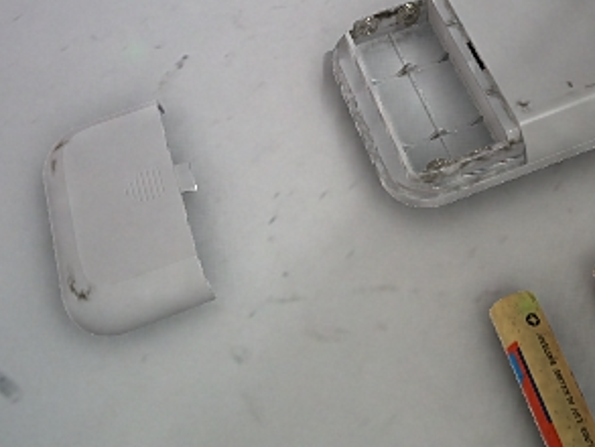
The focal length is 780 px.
the spot at pixel (571, 403) camera depth: 14.0 centimeters.
depth of the spot at pixel (301, 399): 16.3 centimeters.
direct distance the spot at pixel (273, 271)–the spot at pixel (344, 84): 4.9 centimeters.
